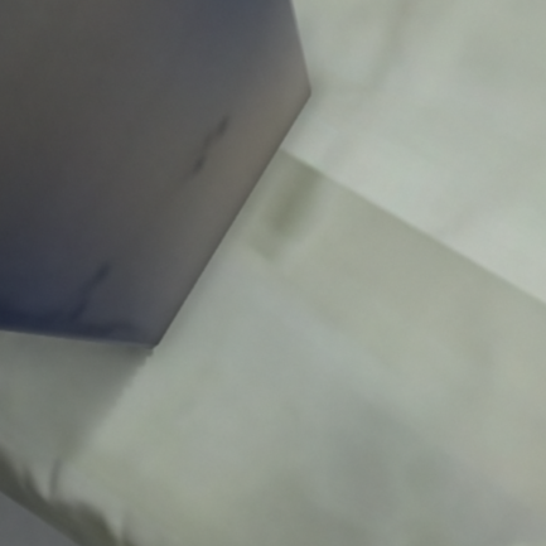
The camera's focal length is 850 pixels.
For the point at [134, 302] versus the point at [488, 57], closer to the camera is the point at [134, 302].
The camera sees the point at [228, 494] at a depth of 369 mm.
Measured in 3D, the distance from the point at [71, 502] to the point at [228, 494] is 74 mm.
